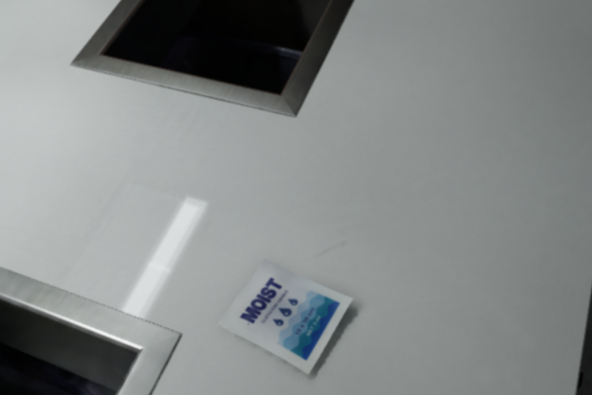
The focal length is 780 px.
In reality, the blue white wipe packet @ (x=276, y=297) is 5.8cm wide.
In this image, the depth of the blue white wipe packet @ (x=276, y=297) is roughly 44.6cm.
